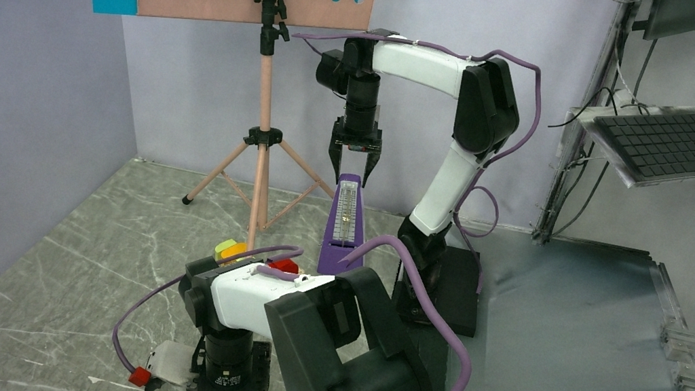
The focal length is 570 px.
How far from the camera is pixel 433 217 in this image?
988 mm

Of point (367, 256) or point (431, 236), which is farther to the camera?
point (367, 256)

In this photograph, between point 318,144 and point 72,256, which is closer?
point 72,256

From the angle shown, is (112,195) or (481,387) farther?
(112,195)

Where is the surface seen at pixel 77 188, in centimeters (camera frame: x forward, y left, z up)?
(124.4, 58.8, 1.5)

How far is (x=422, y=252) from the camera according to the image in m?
1.029

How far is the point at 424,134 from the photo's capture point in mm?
1279

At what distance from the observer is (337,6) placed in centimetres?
101.1

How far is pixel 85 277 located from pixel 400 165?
2.310ft

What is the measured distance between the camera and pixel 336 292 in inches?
18.10

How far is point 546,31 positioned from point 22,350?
3.576ft

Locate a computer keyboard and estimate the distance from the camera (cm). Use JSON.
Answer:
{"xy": [648, 149], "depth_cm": 95.3}

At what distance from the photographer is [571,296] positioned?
1161 millimetres

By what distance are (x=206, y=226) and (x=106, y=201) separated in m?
0.240

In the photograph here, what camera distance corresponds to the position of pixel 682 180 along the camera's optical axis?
3.127ft

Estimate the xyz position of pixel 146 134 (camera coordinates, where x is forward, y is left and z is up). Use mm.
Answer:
(1424, 501, 151)

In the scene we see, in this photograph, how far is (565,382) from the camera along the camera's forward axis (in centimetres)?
97.6

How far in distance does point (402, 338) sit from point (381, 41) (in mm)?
607

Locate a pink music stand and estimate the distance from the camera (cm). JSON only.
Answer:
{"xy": [334, 19], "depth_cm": 102.5}
